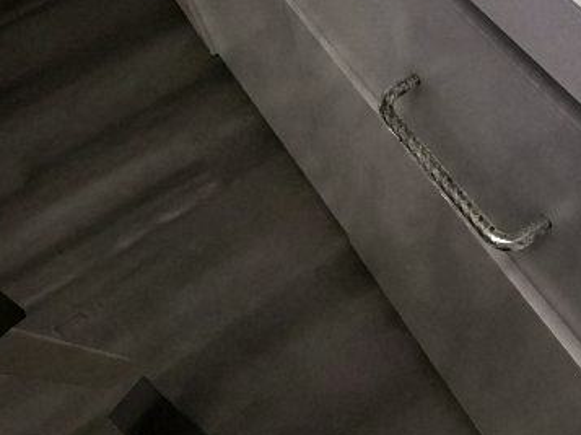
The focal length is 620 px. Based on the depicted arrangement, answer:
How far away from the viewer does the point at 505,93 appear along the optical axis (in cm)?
24.0

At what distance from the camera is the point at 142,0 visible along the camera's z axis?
1376mm

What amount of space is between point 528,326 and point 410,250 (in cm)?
20.1

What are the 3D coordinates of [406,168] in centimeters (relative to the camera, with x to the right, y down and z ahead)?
(8.0, -3.4, 42.0)

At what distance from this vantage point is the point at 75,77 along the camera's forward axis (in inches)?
51.99

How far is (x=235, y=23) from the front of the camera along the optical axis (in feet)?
2.511

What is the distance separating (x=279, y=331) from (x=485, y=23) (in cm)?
85.0

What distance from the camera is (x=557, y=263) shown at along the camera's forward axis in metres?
0.295

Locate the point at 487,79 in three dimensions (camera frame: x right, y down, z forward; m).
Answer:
(0.083, -0.058, 0.247)

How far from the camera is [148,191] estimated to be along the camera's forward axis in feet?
3.878

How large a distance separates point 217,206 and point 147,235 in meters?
0.129

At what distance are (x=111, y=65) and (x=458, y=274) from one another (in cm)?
105.4

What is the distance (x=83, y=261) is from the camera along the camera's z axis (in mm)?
1152

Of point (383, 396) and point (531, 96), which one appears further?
point (383, 396)

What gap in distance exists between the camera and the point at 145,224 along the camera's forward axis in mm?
1157

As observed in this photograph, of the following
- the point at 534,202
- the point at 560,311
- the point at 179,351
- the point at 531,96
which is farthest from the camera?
the point at 179,351

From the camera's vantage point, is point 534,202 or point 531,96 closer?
point 531,96
